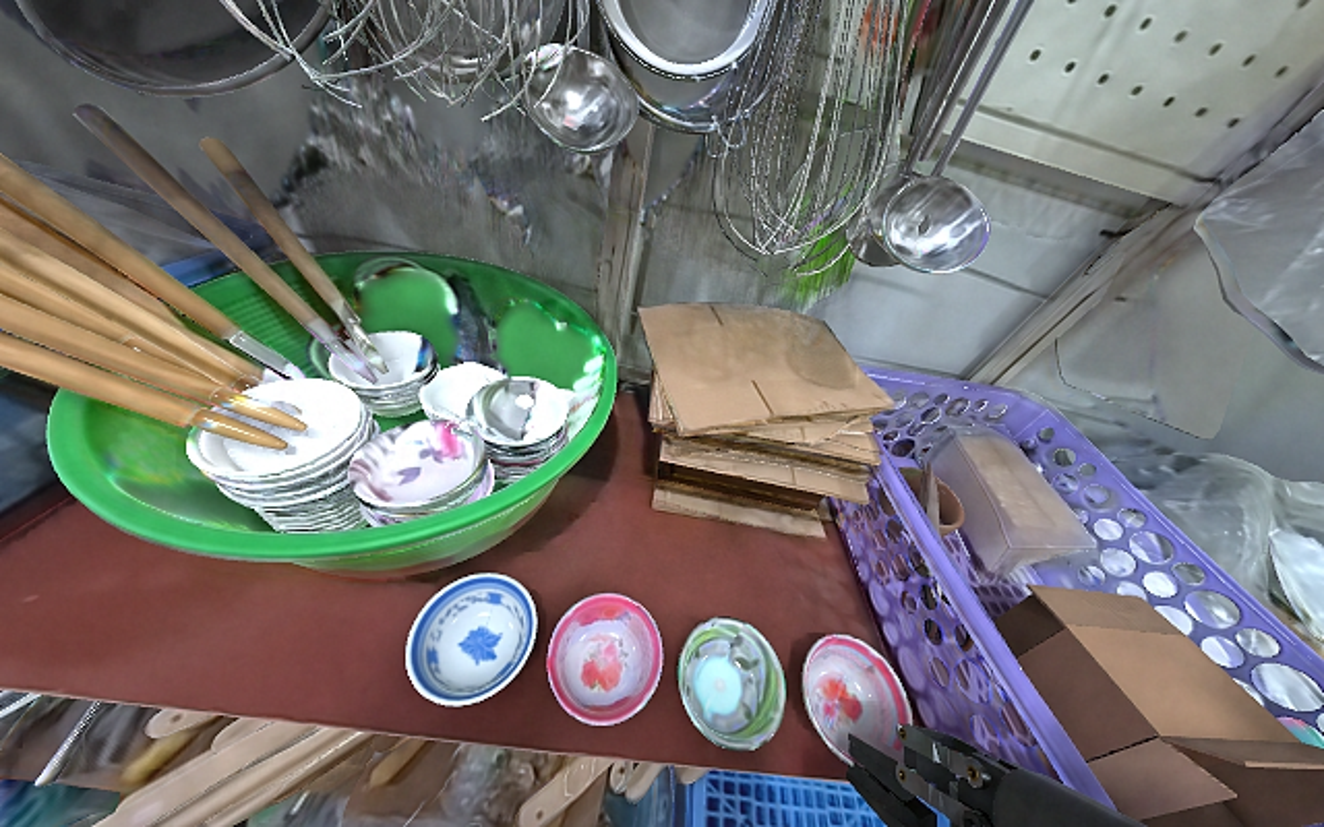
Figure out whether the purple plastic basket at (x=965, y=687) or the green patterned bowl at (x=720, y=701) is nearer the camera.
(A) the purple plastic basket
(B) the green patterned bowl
(B) the green patterned bowl
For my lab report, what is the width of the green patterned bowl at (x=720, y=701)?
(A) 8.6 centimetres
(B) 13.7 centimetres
(A) 8.6 centimetres
